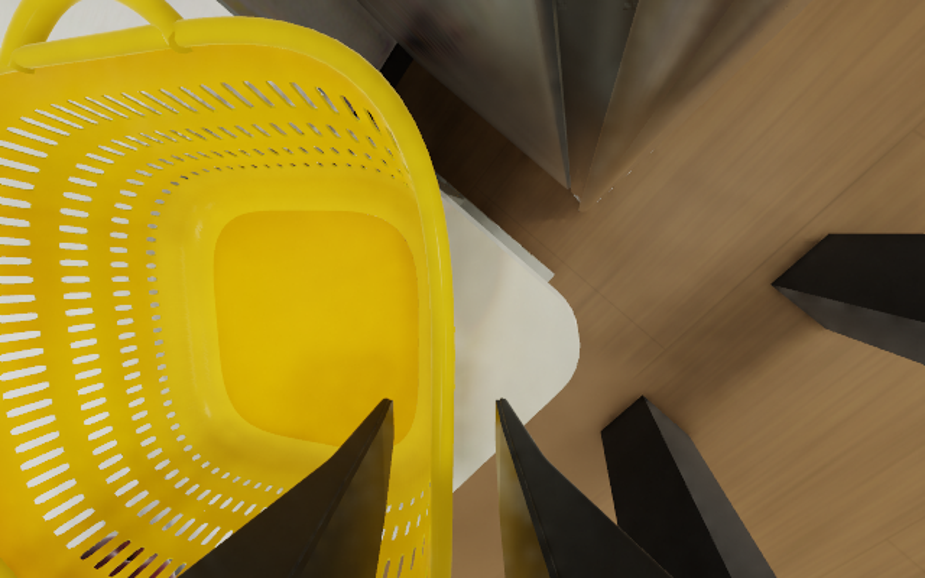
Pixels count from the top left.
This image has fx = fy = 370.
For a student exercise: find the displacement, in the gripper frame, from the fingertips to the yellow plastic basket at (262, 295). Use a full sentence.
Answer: Your fingertips get to the yellow plastic basket at (262, 295) if you move the hand 9.7 cm left, 1.9 cm up and 9.2 cm forward.
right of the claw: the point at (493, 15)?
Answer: yes
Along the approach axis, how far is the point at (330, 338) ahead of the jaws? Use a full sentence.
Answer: The approach depth from the fingertips to the point at (330, 338) is about 8.1 cm.
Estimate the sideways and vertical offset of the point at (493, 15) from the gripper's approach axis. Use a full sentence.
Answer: In the tool frame, pointing the fingers straight at the point at (493, 15) calls for a shift of 2.0 cm right and 15.2 cm up.
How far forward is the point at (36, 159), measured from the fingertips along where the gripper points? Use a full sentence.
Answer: The fingertips would draw even with the point at (36, 159) after a forward move of 4.9 cm.
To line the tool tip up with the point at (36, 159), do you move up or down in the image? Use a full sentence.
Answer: Per the wrist feed, pointing the jaws at the point at (36, 159) needs a move up.
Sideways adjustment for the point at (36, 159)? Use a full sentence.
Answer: Taken left-right from the claw, the point at (36, 159) is located 15.5 cm left.
